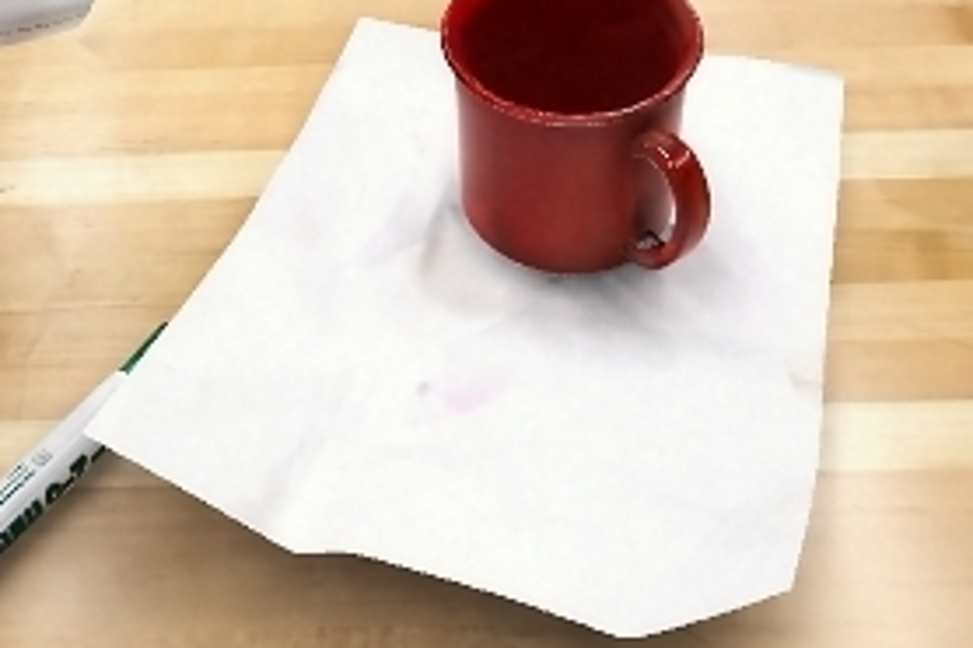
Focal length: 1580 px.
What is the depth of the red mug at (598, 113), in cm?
53.8
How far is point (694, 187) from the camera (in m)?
0.509
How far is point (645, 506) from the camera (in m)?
0.468
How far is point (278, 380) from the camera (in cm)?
50.8
